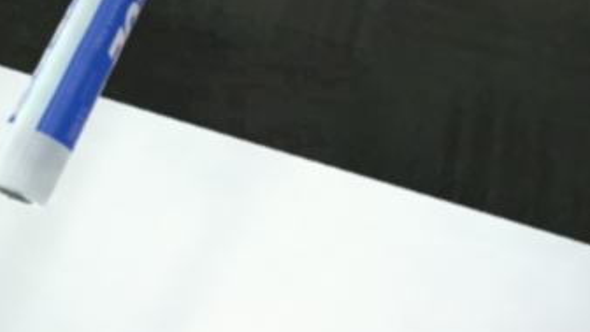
**Question:** The blue marker at pixel (28, 176) — depth?
**Answer:** ~0.8 ft

**Question:** Judging from the image, how far is the surface at (202, 273) from the blue marker at pixel (28, 176)?
**Answer:** ~0.5 ft

**Question:** Next, the distance between the surface at (329, 245) and the surface at (338, 106).
**Answer:** ~2.9 ft

**Question:** Work out how far the surface at (561, 51) is from the camera's viewpoint.
**Answer:** ~4.5 ft

**Question:** What's the camera's distance to the surface at (338, 106)?
**Answer:** ~4.2 ft

**Question:** distance camera the surface at (467, 164)
**Answer:** ~4.1 ft

**Question:** Give me the depth of the surface at (329, 245).
**Answer:** ~1.3 ft

**Question:** Guess how far the surface at (295, 48) is from the lens.
**Answer:** ~4.4 ft

